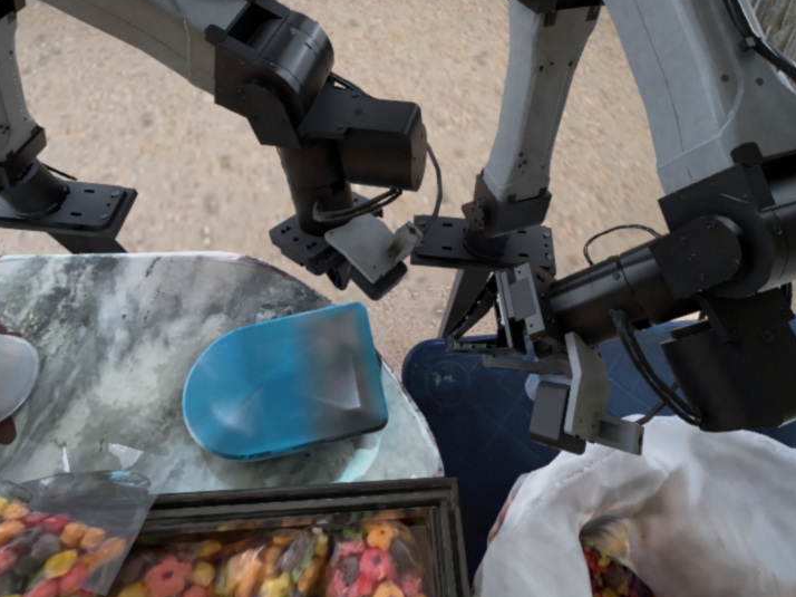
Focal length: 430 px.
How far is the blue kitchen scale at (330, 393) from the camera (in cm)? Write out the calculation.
Actual size ~ 20.5 cm
Opposite edges: (183, 408), (377, 365)
Size in pixels = sqrt((377 - 183)**2 + (408 - 365)**2) = 199 px
Depth = focal length * actual size / size in pixels = 430 * 20.5 / 199 = 44.3 cm
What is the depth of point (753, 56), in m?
0.217
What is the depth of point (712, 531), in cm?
43.7
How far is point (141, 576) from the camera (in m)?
0.247
